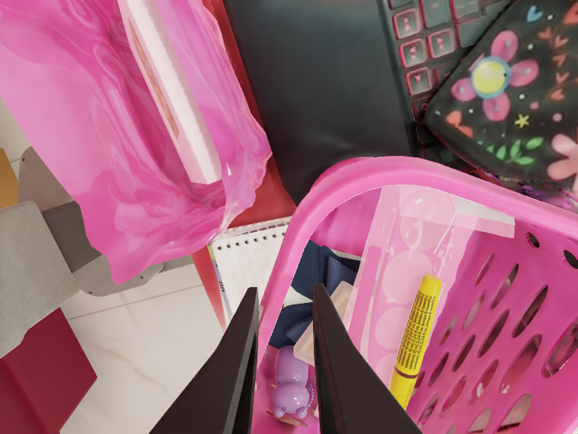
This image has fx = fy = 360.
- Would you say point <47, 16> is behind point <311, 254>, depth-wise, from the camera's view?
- No
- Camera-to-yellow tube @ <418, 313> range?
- 0.244 m
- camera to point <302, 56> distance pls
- 0.252 m
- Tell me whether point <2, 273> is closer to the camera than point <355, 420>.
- No
